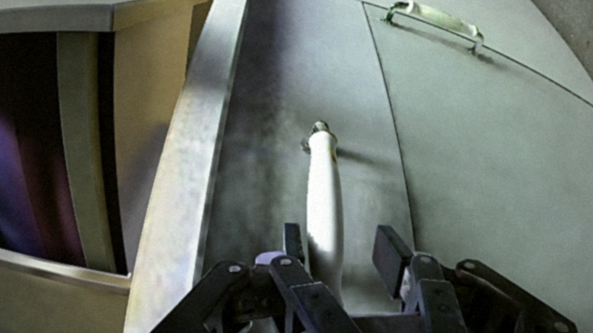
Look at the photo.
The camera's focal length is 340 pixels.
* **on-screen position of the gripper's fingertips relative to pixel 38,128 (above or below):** Below
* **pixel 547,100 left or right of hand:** Right
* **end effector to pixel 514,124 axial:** 155 mm
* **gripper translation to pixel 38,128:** 229 mm left / 56 mm up / 83 mm forward
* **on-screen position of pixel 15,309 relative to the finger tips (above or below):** Below
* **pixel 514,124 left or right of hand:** Right
